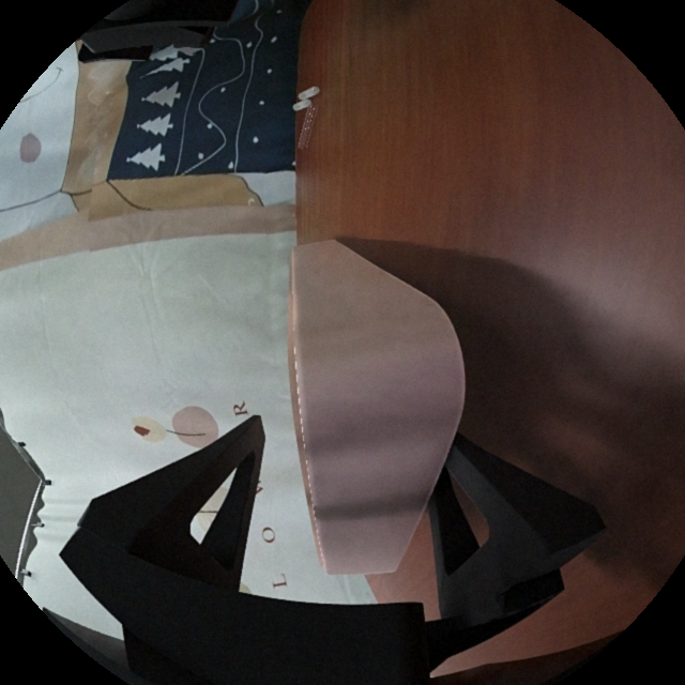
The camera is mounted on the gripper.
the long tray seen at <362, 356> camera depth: 68 millimeters
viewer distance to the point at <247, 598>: 28 millimeters
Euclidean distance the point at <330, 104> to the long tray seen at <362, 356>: 301 millimeters
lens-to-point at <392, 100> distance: 132 millimeters
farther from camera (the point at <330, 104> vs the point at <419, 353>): the point at <330, 104>
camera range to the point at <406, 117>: 127 millimeters
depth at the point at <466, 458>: 65 millimeters
